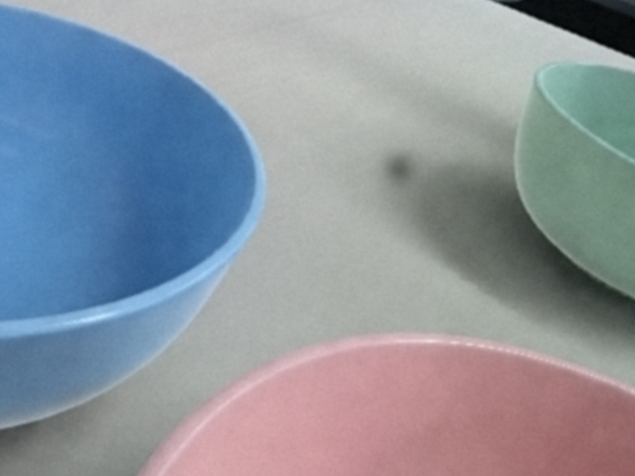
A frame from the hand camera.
Estimate the real-world distance between the surface at <234, 35> and the surface at <629, 190>. Use cm. -> 23.7 cm
From where this photo was taken, how far away is the surface at <234, 35> (cm)? -> 39.5 cm
Is it more than 7 cm from the camera to the surface at <192, 473>? (yes/no) -> yes
Let me know the depth of the surface at <629, 190>. Use cm. -> 23.6 cm
What distance separates the surface at <10, 344> from the camera (cm)? -> 9.3 cm
Range to the surface at <513, 46> (cm)? -> 55.2 cm
I'd like the distance from the camera to the surface at <583, 13>. Use cm. -> 175.6 cm
